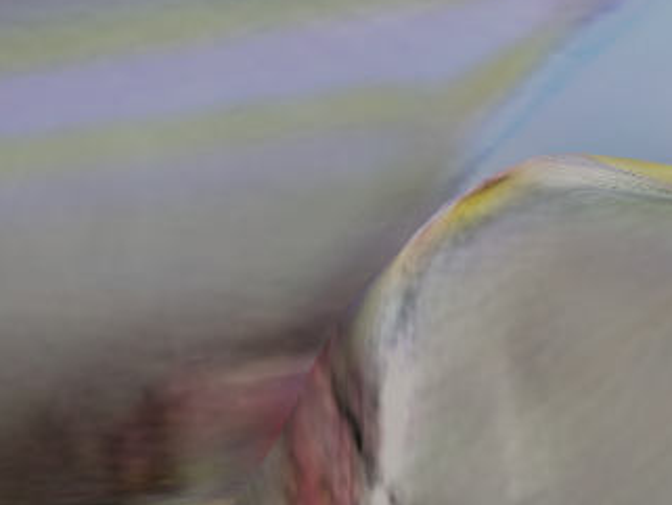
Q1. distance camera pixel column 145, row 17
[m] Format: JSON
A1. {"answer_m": 0.298}

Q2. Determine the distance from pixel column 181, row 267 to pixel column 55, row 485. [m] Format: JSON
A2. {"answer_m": 0.037}

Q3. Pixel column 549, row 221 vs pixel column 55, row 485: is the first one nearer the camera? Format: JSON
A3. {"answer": true}

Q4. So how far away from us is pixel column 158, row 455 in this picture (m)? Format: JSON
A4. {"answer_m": 0.313}

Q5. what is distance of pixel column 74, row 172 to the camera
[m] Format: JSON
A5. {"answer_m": 0.295}

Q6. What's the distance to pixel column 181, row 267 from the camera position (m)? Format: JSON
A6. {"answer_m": 0.298}

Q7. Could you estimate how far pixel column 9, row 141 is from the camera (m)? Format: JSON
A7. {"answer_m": 0.294}

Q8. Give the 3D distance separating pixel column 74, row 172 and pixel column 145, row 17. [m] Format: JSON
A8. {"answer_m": 0.021}

